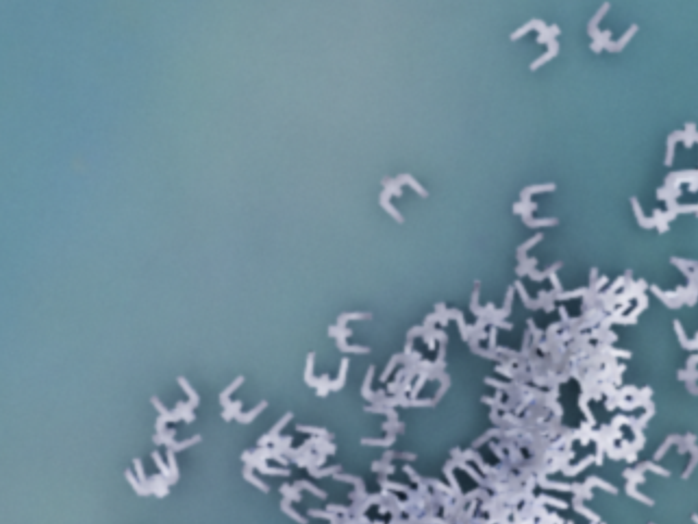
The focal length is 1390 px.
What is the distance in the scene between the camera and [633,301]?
224 millimetres

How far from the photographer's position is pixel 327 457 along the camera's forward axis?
0.756 ft

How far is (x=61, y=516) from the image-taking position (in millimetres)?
234

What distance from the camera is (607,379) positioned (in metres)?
0.225

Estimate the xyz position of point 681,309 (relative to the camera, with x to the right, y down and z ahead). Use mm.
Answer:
(54, 8, 224)

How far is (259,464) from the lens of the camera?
228mm

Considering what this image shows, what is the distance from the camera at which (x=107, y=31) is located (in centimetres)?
22.2

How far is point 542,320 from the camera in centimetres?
22.6

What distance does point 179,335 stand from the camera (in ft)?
0.750
